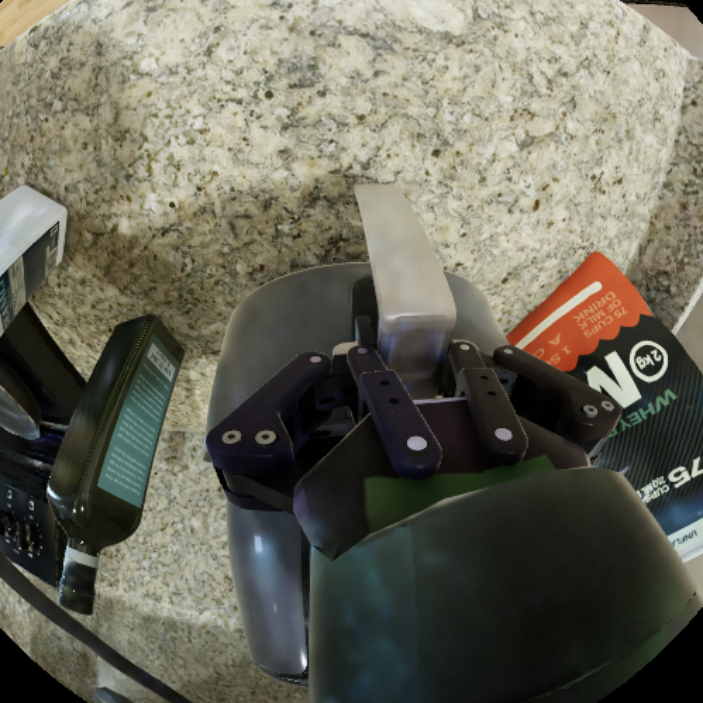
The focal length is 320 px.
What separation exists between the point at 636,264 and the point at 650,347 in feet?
0.523

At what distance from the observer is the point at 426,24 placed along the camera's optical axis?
0.127m

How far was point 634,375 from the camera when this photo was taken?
0.205 metres

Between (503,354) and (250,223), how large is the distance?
0.215 metres

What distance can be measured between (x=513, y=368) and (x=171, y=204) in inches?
10.54

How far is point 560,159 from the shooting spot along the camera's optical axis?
20.3 centimetres

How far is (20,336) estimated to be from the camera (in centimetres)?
25.5

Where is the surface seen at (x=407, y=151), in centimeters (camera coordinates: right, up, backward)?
(4.4, 14.8, -20.3)

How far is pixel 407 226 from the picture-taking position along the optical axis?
0.145 m

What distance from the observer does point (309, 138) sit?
0.191 meters

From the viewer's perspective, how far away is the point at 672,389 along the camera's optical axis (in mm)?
172

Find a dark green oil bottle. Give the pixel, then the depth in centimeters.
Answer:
(120,395), 23.0 centimeters

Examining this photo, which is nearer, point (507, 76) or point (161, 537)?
point (507, 76)

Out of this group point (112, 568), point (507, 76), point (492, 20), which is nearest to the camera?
point (492, 20)

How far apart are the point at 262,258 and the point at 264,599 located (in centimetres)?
26.4

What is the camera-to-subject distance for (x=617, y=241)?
26.8cm

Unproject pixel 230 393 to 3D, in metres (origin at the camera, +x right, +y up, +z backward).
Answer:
(-0.074, -0.027, -0.185)

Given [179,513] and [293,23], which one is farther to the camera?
[179,513]
